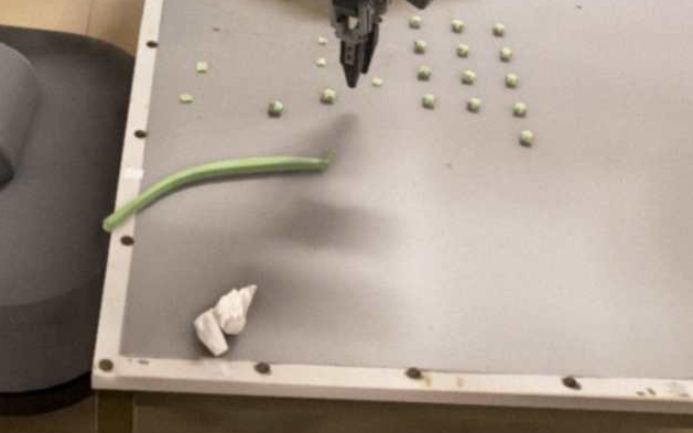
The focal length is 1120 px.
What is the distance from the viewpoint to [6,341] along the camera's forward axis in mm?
1327

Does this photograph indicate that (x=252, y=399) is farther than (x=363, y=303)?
No

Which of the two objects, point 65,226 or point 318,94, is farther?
point 65,226

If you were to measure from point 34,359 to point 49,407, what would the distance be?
93 millimetres

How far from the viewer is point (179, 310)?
0.940m

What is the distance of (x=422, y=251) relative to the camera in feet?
3.383

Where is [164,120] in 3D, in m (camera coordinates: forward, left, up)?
(1.112, 0.181, 0.096)

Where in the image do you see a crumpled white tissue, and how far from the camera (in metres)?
(238,305), 0.917 metres

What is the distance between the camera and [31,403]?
1.410 meters

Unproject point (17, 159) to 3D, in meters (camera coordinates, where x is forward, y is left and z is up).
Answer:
(1.424, 0.419, 0.073)

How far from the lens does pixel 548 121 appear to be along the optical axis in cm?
120.3

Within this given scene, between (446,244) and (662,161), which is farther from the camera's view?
(662,161)

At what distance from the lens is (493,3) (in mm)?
1359

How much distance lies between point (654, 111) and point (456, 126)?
242mm

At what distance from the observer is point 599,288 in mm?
1030

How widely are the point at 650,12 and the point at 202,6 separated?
565 millimetres

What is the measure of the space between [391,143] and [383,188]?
7.1cm

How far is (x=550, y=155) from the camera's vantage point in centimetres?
116.1
